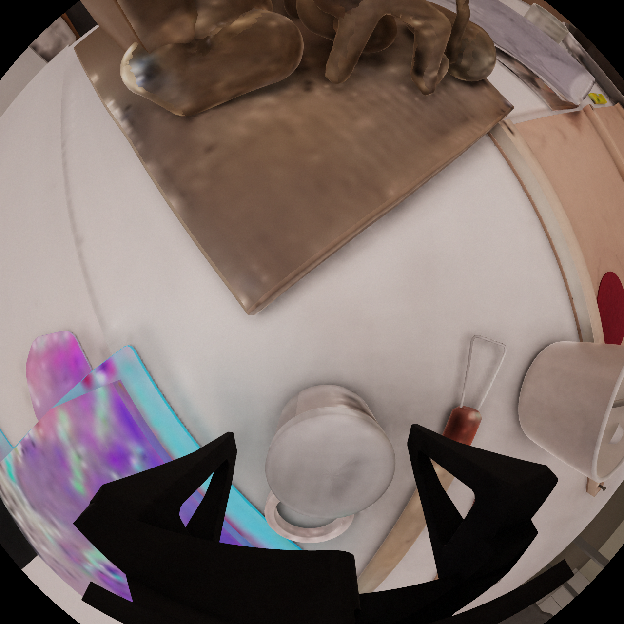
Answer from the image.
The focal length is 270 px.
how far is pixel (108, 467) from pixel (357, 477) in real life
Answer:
Pixel (357, 477) and pixel (108, 467) are 189mm apart.
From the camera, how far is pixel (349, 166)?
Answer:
Pixel (349, 166) has a depth from the camera of 133mm.
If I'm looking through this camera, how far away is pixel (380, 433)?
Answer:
The range from the camera to pixel (380, 433) is 105mm.
